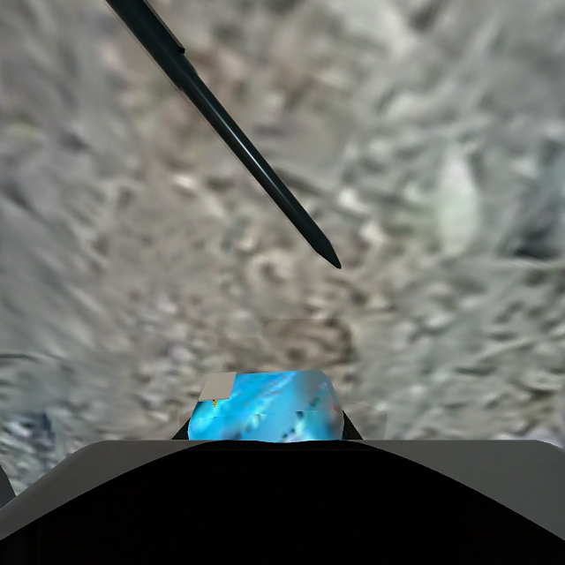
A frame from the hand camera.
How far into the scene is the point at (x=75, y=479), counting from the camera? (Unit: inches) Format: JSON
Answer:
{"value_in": 0.4}
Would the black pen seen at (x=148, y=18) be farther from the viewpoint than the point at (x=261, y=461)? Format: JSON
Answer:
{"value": true}
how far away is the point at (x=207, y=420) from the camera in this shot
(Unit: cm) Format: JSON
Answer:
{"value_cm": 7.2}
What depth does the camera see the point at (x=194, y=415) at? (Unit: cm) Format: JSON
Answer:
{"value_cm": 7.5}
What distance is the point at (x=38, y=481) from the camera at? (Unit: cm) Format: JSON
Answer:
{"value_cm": 1.1}
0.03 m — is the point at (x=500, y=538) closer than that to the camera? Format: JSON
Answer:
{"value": true}
